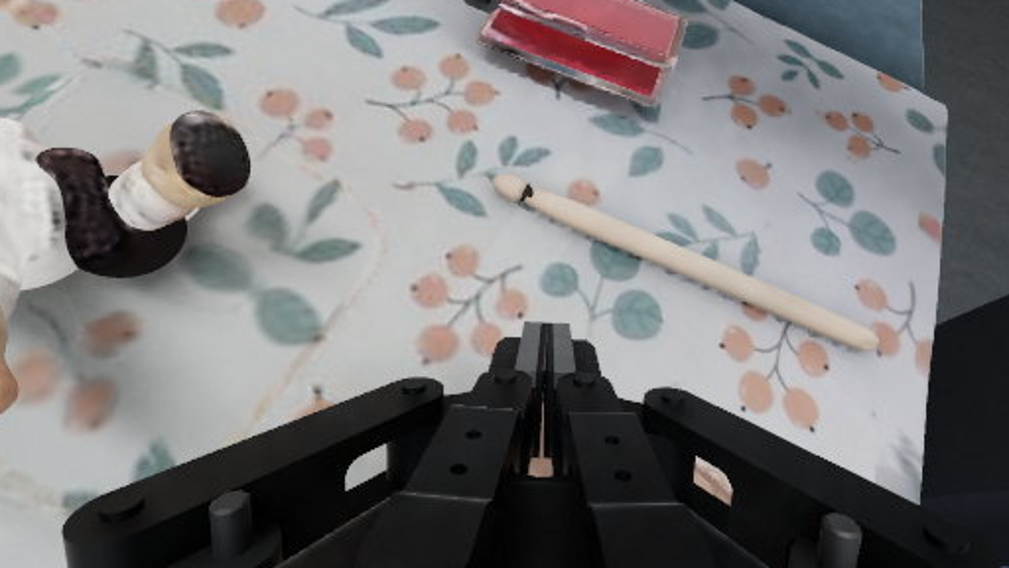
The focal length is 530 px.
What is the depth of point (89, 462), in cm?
21.3
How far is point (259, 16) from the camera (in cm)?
34.5
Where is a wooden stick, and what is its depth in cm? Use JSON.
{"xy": [759, 296], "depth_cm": 30.7}
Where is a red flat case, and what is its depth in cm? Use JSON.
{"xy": [529, 22], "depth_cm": 35.9}
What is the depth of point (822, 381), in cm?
30.5
